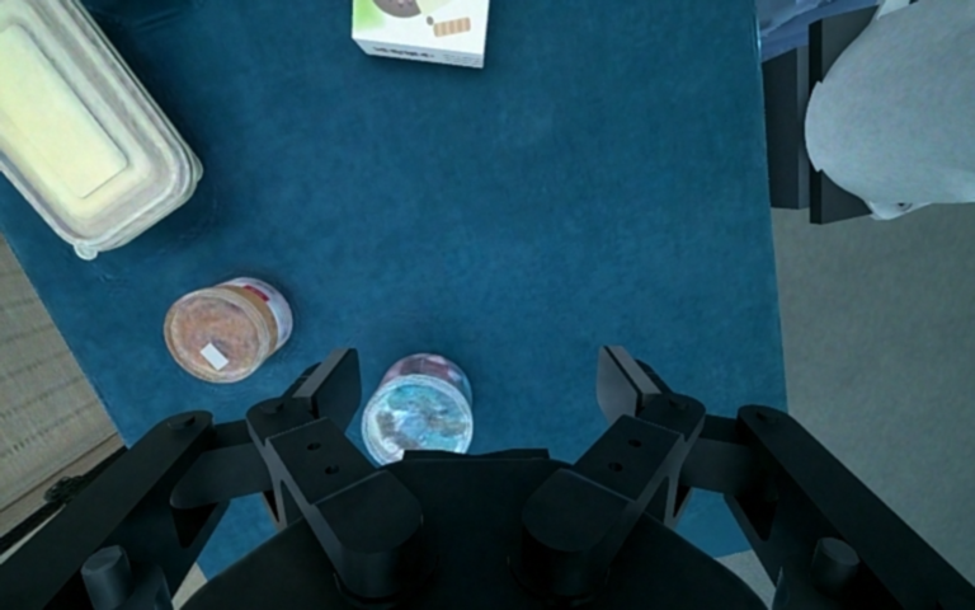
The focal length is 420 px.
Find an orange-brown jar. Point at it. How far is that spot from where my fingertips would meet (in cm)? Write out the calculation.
Where the fingertips would meet: pixel (479, 365), depth: about 15.6 cm
Orange-brown jar: pixel (283, 324), depth: about 40.0 cm
Ahead = object depth - fingertip depth = 40.0 - 15.6 = 24.4 cm
Right of the fingertips: about -19.2 cm
Down from the fingertips: about -0.3 cm
Total distance = sqrt(ahead^2 + right^2 + down^2) = sqrt(24.4^2 + (-19.2)^2 + (-0.3)^2) = 31.0 cm
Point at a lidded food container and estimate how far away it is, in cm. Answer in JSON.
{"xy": [192, 172], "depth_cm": 32.7}
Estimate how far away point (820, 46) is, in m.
0.35
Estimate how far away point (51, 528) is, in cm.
6.8
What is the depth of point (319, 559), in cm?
6.3
